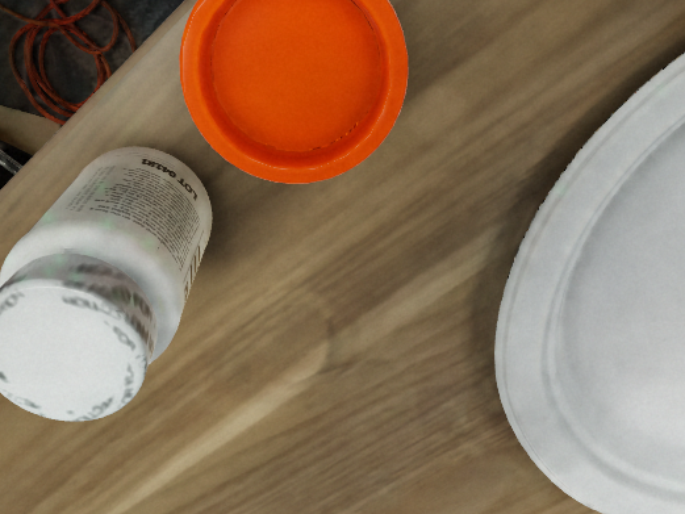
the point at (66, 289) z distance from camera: 5.6 inches
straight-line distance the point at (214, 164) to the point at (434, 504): 7.1 inches
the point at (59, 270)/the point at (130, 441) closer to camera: the point at (59, 270)
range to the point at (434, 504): 11.6 inches
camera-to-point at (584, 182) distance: 7.7 inches
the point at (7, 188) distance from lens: 8.6 inches
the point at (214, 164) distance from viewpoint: 8.5 inches
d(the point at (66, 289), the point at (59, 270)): 0.3 inches
